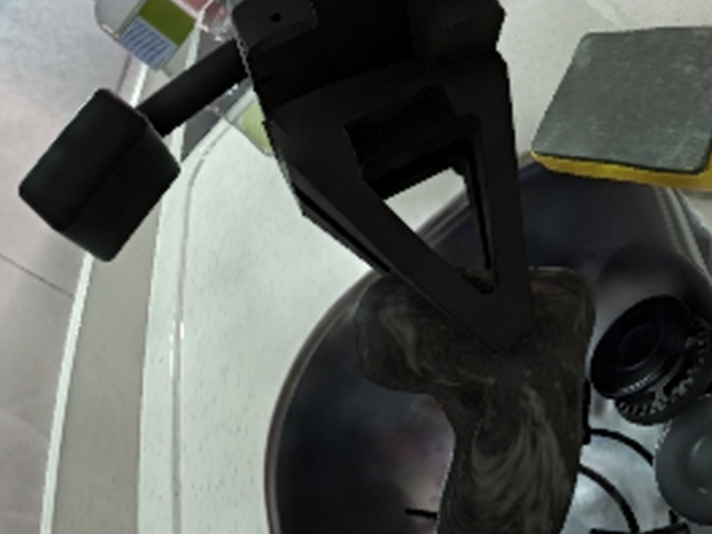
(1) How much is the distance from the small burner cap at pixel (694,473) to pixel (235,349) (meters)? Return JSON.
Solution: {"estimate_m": 0.327}
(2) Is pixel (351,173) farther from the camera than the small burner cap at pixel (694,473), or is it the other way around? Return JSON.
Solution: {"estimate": "small burner cap at pixel (694,473)"}
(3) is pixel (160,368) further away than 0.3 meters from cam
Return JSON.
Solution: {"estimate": true}
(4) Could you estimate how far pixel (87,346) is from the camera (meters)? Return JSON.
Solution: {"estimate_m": 0.559}
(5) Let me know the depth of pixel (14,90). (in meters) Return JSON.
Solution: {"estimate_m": 0.721}
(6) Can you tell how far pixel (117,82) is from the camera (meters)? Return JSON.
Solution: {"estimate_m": 0.920}
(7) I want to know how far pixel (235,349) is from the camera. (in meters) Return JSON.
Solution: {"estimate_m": 0.500}
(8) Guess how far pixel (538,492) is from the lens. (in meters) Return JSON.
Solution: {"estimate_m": 0.175}
